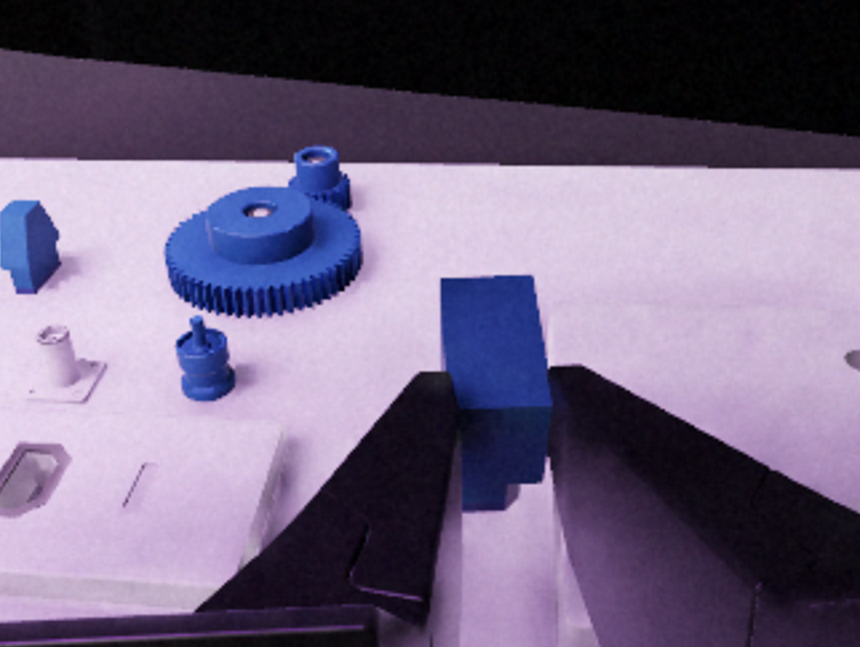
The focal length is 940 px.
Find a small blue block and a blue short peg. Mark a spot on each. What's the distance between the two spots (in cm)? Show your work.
Small blue block: pixel (36, 263), depth ≈ 29.1 cm
Blue short peg: pixel (215, 378), depth ≈ 24.5 cm
Difference across the image ≈ 7.1 cm
Depth difference = 29.1 - 24.5 = 4.6 cm
Distance = √(difference across the image² + depth difference²) = √(7.1² + 4.6²) = 8.5 cm
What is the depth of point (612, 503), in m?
0.09
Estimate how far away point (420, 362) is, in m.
0.26
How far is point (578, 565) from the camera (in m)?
0.10
